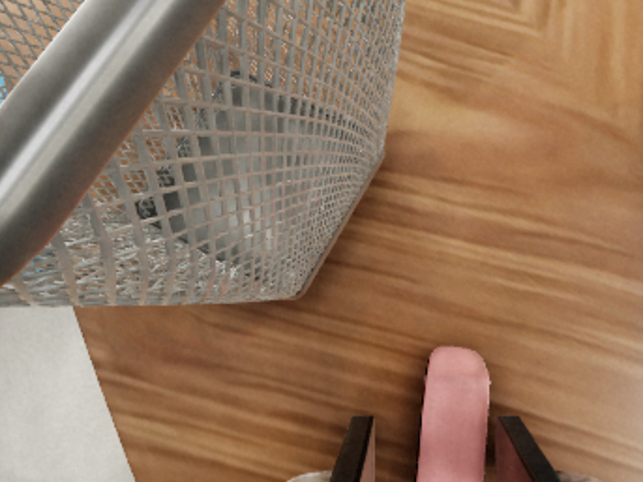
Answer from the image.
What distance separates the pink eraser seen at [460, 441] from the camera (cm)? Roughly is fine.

10

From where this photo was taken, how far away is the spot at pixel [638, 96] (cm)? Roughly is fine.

12

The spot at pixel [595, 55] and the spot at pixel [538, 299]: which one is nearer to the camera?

spot at pixel [538, 299]

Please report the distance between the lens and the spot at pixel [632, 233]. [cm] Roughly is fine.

11

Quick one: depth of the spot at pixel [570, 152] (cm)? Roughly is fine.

12

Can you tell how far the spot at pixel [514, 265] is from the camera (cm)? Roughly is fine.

12

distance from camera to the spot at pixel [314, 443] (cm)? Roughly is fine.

12

